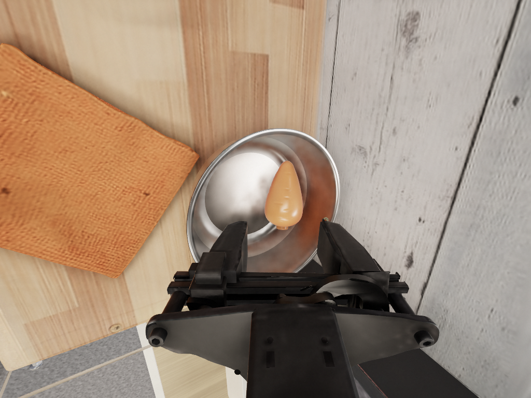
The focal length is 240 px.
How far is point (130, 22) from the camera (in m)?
0.131
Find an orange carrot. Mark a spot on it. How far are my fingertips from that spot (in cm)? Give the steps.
Where the fingertips would meet: at (283, 236), depth: about 14.3 cm
Orange carrot: at (290, 204), depth: about 18.7 cm
Forward = object depth - fingertip depth = 18.7 - 14.3 = 4.4 cm
Right of the fingertips: about 0.9 cm
Down from the fingertips: about -1.8 cm
Straight-line distance = sqrt(forward^2 + right^2 + down^2) = sqrt(4.4^2 + 0.9^2 + (-1.8)^2) = 4.8 cm
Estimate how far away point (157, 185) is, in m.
0.157
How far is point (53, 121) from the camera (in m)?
0.122
